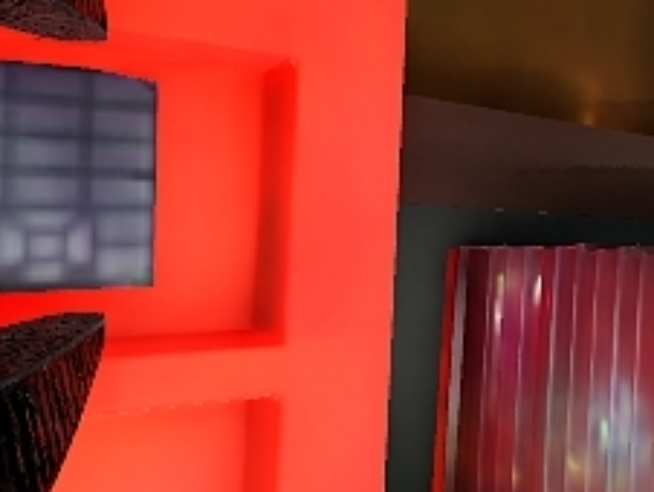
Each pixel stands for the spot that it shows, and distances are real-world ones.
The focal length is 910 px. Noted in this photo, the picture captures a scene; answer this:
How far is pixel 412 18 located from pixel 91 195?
1.078 metres

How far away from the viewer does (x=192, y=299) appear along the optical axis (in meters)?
0.235

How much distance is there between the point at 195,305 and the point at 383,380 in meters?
0.055

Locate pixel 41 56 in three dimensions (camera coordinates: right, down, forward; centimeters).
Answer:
(-6.3, -4.3, 21.2)

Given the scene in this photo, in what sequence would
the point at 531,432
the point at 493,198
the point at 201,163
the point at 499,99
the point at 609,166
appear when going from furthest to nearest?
the point at 499,99 > the point at 609,166 > the point at 493,198 > the point at 531,432 > the point at 201,163

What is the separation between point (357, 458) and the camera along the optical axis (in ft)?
0.812

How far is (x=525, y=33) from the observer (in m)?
1.360

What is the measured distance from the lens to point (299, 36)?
0.230 meters

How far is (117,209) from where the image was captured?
8.67 inches

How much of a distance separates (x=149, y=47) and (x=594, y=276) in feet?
0.431

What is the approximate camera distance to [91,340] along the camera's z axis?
187 mm

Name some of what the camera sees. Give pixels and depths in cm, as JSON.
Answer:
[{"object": "grey keypad", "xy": [21, 134], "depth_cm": 20.8}]

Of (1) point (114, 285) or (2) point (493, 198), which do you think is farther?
(2) point (493, 198)

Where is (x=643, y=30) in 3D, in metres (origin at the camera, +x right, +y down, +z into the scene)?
(0.556, -0.379, 1.521)

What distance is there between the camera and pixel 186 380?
220 millimetres

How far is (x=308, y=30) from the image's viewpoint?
231 mm

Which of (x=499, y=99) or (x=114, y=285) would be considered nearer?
(x=114, y=285)

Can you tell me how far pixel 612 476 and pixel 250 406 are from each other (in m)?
0.098
